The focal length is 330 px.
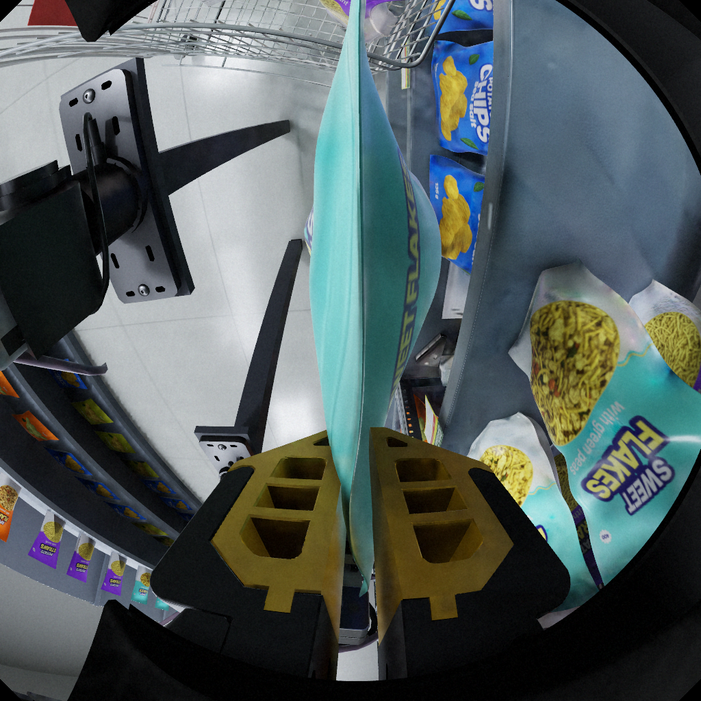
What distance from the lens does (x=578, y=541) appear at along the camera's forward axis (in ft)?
0.888

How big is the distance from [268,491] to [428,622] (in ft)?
0.138

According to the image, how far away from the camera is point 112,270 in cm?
23.6

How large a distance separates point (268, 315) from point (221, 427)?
39.1 centimetres

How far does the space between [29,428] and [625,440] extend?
1.972m

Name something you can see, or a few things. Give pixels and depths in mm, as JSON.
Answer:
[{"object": "price card", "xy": [432, 431], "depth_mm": 492}, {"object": "teal snack bag", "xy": [384, 238], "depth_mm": 79}, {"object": "wire shopping cart", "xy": [178, 53], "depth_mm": 359}]

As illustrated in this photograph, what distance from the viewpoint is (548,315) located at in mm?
255

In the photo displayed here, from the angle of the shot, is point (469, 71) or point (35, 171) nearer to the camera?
point (35, 171)

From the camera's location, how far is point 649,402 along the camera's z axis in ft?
0.526

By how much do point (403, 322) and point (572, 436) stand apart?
0.222 m

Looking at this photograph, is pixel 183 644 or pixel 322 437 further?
pixel 322 437

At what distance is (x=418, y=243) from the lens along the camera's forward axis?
0.348ft

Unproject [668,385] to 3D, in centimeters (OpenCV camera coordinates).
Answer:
(22.5, 2.5, 15.6)

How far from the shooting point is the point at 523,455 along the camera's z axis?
38.4 cm

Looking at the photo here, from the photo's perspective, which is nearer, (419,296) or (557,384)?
(419,296)

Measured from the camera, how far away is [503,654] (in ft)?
0.031

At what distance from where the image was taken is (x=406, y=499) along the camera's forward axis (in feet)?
0.205

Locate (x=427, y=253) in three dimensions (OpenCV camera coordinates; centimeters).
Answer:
(3.0, -3.8, 12.2)
